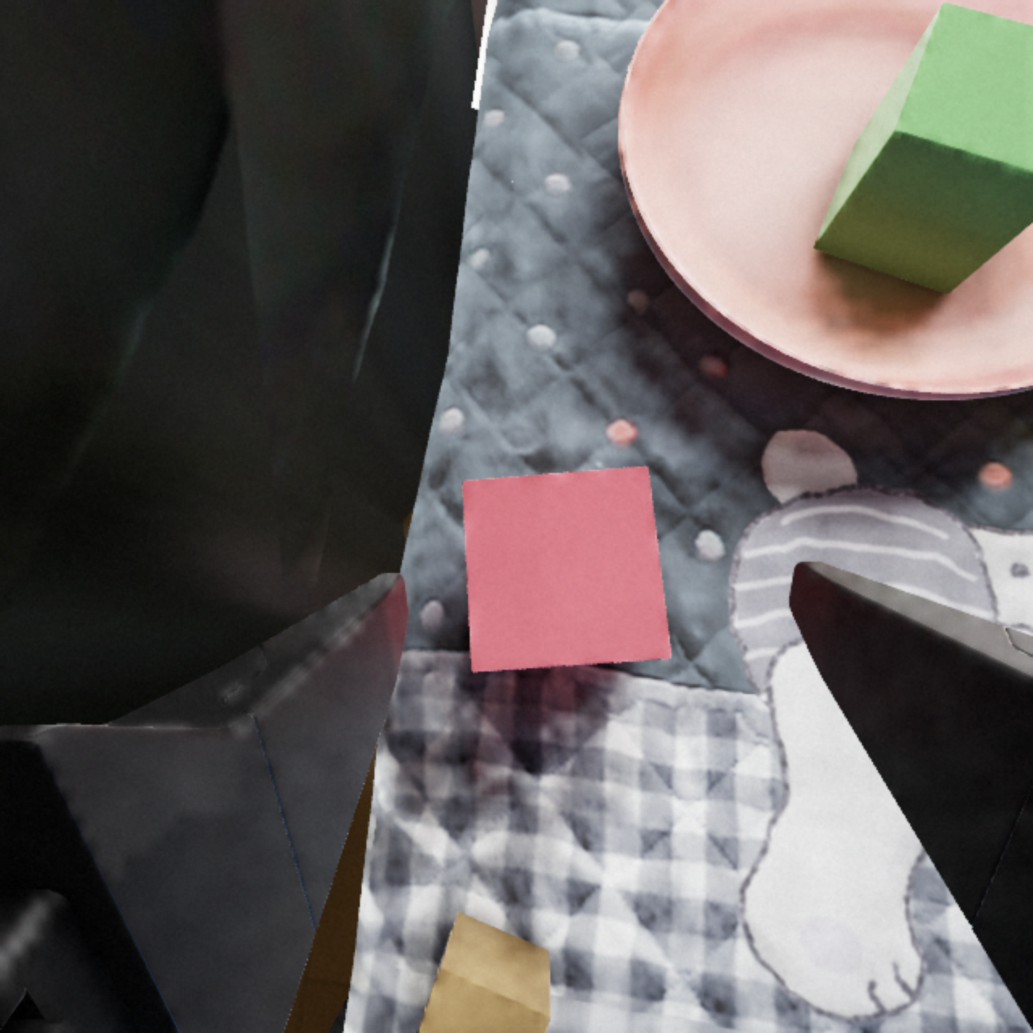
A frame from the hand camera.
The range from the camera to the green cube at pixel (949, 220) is 0.173 m.
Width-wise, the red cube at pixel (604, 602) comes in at 0.049 m.
